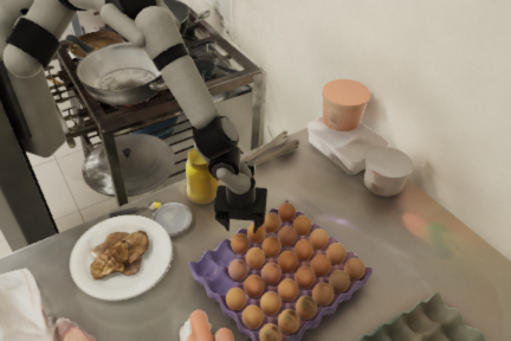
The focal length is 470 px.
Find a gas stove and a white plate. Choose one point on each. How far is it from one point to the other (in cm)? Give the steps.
Gas stove: at (76, 130), depth ≈ 163.2 cm
White plate: at (156, 262), depth ≈ 107.2 cm
Offset across the image ≈ 49.0 cm
Depth offset = 163.2 - 107.2 = 56.0 cm
Distance = √(offset across the image² + depth offset²) = √(49.0² + 56.0²) = 74.4 cm
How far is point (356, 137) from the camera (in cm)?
128.3
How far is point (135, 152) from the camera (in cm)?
215.3
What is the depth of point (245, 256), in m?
1.04
